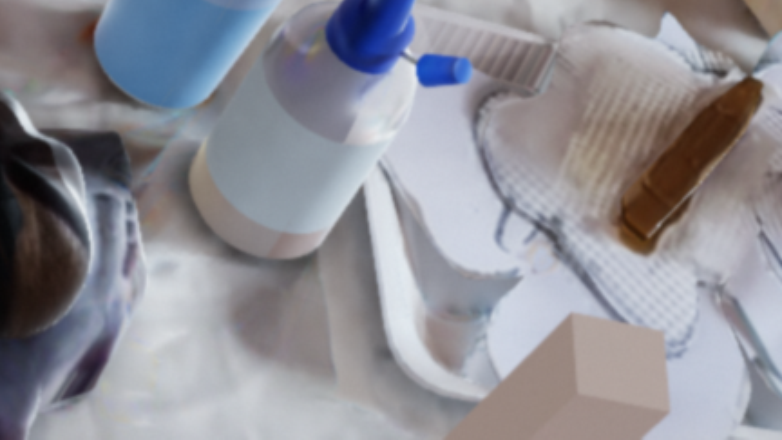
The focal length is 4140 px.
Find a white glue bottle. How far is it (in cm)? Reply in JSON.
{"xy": [324, 133], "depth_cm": 159.8}
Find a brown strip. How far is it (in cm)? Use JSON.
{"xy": [715, 138], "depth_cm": 176.9}
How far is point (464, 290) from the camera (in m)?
1.685
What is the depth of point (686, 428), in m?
1.661
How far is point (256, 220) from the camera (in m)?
1.638
